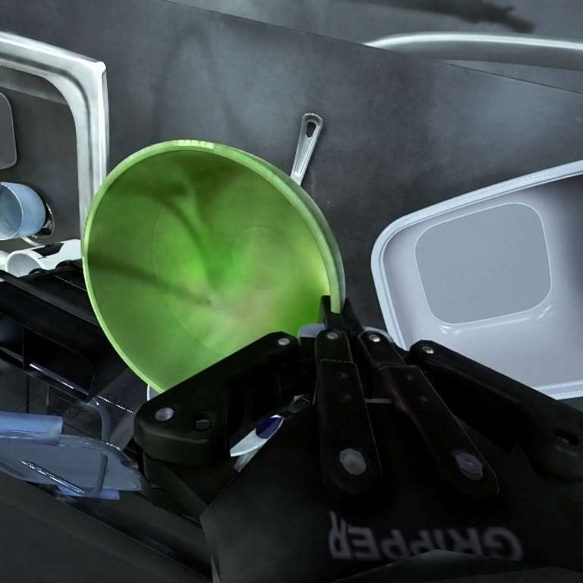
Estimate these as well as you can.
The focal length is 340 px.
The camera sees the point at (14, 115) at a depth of 0.544 m.
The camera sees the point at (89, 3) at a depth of 0.331 m.
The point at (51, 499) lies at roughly 0.479 m from the camera.
